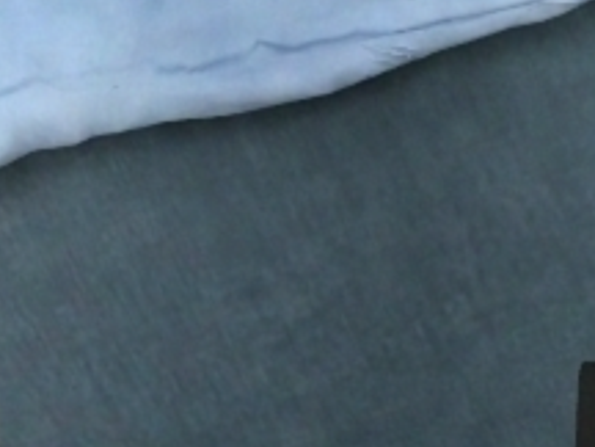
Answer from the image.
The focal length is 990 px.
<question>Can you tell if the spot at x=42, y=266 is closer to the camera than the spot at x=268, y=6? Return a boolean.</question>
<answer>False</answer>
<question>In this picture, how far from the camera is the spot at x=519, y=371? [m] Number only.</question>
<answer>0.268</answer>
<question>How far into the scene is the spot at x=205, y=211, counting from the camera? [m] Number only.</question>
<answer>0.267</answer>
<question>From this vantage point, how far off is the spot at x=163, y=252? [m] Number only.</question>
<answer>0.272</answer>
